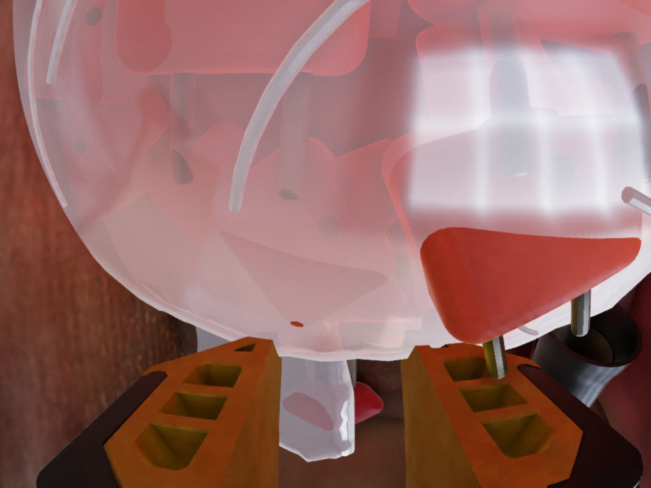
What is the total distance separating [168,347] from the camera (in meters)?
0.119

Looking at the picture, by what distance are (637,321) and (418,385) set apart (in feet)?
0.378

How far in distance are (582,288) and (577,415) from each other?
24 millimetres

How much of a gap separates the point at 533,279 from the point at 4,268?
0.316 feet

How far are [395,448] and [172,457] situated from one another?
111 millimetres

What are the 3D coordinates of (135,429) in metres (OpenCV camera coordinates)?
(-0.030, 0.029, 0.042)

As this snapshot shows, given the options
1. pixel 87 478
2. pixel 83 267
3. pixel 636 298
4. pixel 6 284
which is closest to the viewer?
pixel 87 478

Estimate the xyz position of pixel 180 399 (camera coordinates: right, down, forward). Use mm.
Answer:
(-28, 30, 56)

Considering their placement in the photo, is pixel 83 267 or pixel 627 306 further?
pixel 627 306

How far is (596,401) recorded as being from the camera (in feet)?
0.404

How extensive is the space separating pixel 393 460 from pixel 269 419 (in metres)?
0.087

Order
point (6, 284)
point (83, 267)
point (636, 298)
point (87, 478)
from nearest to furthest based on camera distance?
point (87, 478), point (6, 284), point (83, 267), point (636, 298)

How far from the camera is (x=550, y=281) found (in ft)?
0.114

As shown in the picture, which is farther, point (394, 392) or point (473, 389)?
point (394, 392)

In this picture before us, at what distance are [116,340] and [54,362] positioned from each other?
0.087 feet

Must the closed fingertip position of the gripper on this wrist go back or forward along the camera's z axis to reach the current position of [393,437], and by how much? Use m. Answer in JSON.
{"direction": "forward", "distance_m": 0.042}

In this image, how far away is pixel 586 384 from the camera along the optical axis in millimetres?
79

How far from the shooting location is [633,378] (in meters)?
0.095

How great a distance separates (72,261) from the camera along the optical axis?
0.237 feet

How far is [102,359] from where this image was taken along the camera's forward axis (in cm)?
8.1

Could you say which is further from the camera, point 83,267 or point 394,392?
point 394,392

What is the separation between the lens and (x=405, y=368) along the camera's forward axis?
0.087m

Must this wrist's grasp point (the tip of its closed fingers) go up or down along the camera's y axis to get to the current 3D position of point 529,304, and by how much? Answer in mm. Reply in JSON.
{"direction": "up", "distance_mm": 20}

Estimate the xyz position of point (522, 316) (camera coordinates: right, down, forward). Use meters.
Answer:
(0.025, 0.009, 0.037)

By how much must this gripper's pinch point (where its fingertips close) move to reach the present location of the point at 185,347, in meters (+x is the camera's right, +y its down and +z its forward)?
(-0.065, 0.017, 0.041)

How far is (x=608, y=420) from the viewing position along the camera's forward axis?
11.2 cm

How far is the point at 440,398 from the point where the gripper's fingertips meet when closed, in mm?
42
